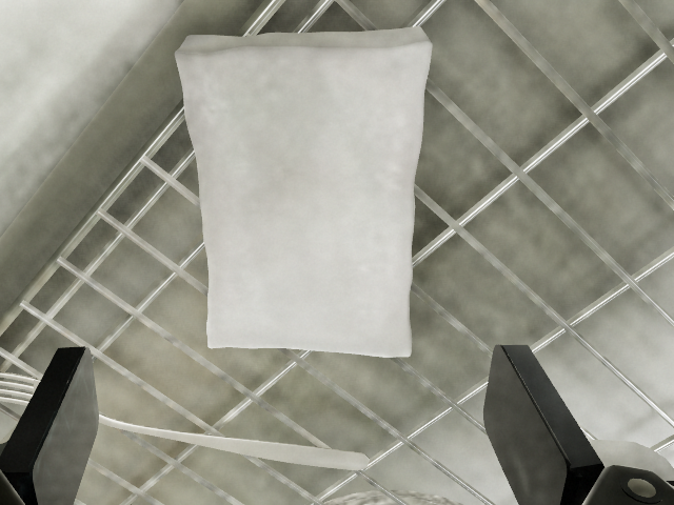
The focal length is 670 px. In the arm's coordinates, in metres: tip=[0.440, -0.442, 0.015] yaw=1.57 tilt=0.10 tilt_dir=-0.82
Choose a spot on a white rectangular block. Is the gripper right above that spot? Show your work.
White rectangular block: at (320, 245)
Going straight down, the gripper lands at: (299, 229)
Error right in the image ≈ 0.007 m
Error up in the image ≈ -0.006 m
Image right, in the arm's axes = (cos(yaw), sin(yaw)) = (cos(1.57), sin(1.57)) = (0.001, 1.000)
Image up, in the arm's axes = (-sin(yaw), cos(yaw)) = (-1.000, 0.001)
Move = error right × image right + error up × image up = 0.007 × (0.001, 1.000) + (-0.006) × (-1.000, 0.001) = (0.006, 0.007) m
Target = tip + move = (0.440, -0.442) + (0.006, 0.007) = (0.446, -0.435) m
Distance to move = √(0.006² + 0.007²) = 0.009 m
Lined up (within 0.02 m)? 0.009 < 0.02, so yes
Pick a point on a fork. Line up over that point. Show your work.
Fork: at (297, 452)
Going straight down, the gripper lands at: (299, 229)
Error right in the image ≈ 0.001 m
Error up in the image ≈ -0.113 m
Image right, in the arm's axes = (cos(yaw), sin(yaw)) = (cos(1.57), sin(1.57)) = (0.001, 1.000)
Image up, in the arm's axes = (-sin(yaw), cos(yaw)) = (-1.000, 0.001)
Move = error right × image right + error up × image up = 0.001 × (0.001, 1.000) + (-0.113) × (-1.000, 0.001) = (0.113, 0.001) m
Target = tip + move = (0.440, -0.442) + (0.113, 0.001) = (0.553, -0.441) m
Distance to move = √(0.113² + 0.001²) = 0.113 m
Lined up to begin with (within 0.02 m)? 0.113 ≥ 0.02, so no
